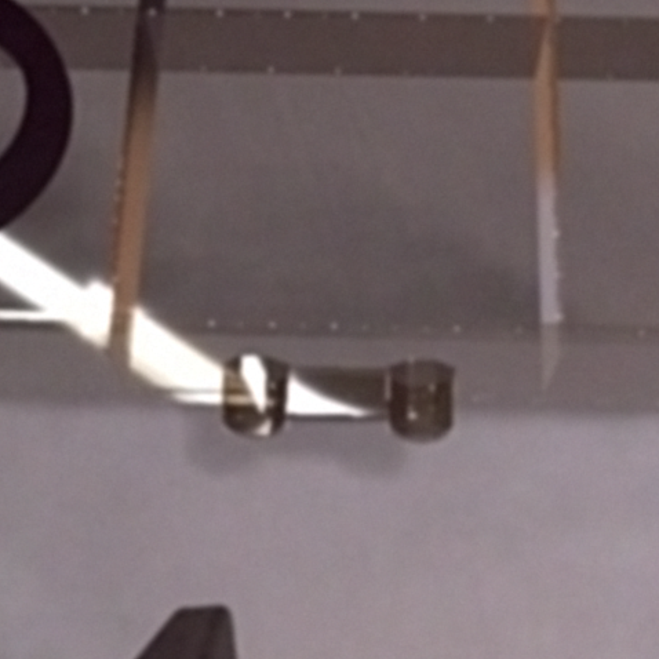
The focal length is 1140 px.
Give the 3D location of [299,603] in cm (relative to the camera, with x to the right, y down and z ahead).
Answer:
(-0.5, 4.4, 18.2)

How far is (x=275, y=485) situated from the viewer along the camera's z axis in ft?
0.624

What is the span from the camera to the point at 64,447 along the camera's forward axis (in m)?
0.194

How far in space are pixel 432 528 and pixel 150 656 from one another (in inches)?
4.01

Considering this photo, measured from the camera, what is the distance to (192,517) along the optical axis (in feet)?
0.618

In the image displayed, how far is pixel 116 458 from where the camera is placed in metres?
0.193

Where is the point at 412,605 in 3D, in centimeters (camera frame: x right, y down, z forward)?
(1.3, 4.5, 18.1)

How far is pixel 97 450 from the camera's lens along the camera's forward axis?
0.194m

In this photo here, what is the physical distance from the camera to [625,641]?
0.582 ft

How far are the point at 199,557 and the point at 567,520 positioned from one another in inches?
2.40

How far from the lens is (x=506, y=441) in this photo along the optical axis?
0.192 meters

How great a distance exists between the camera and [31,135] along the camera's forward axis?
0.167 m

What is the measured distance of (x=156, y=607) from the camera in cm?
18.2

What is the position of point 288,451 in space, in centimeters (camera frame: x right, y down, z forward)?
(-0.7, 2.1, 19.3)
